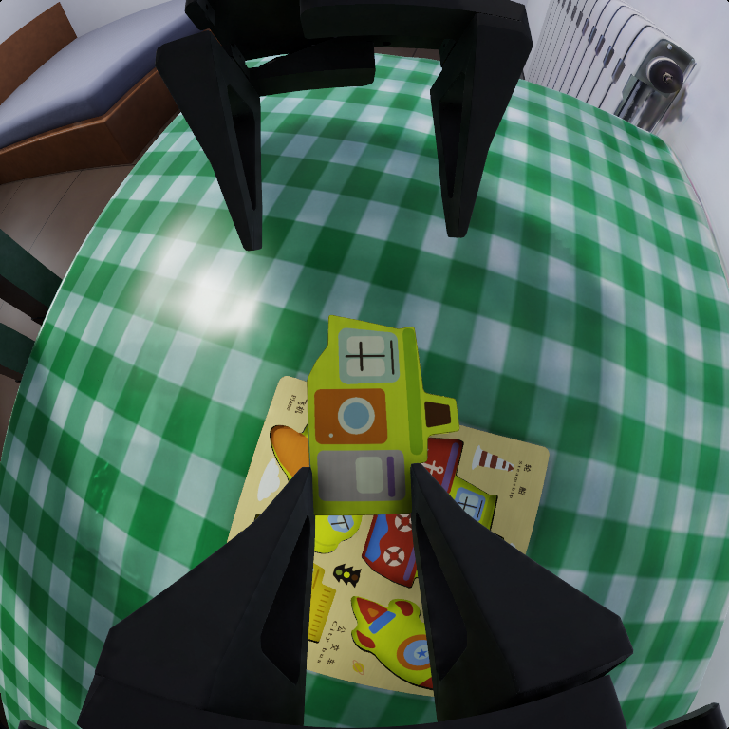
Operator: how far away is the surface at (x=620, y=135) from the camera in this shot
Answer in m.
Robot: Its depth is about 0.316 m.
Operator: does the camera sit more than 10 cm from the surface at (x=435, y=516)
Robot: no
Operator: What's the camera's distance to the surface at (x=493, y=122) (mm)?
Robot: It's 87 mm away.
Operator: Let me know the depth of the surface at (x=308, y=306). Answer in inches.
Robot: Roughly 9.4 in from the viewpoint.
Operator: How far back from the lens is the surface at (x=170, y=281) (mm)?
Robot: I'd say 250 mm.
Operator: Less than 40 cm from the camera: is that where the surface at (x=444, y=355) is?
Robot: yes
